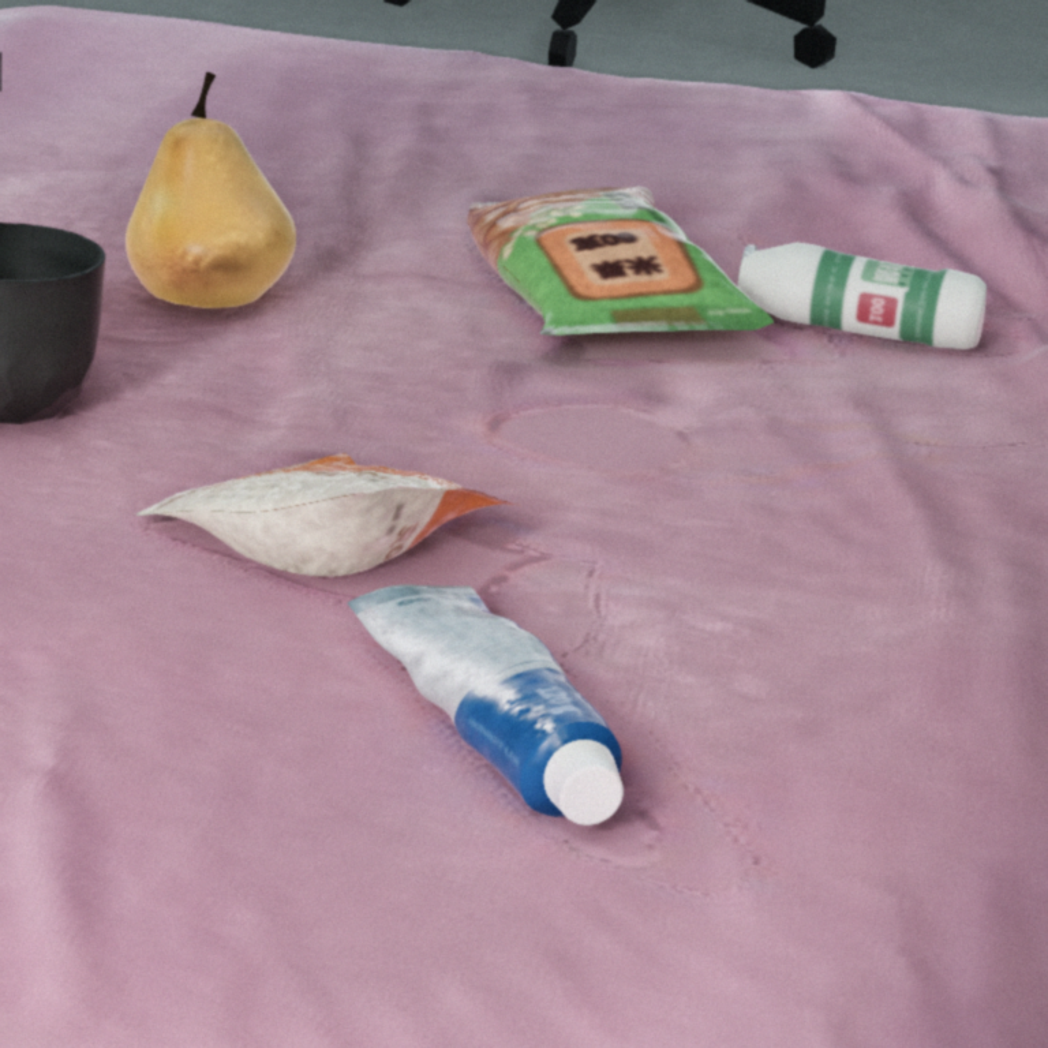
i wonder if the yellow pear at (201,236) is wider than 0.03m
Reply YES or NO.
YES
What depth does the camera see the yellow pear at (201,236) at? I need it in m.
Maybe 1.64m.
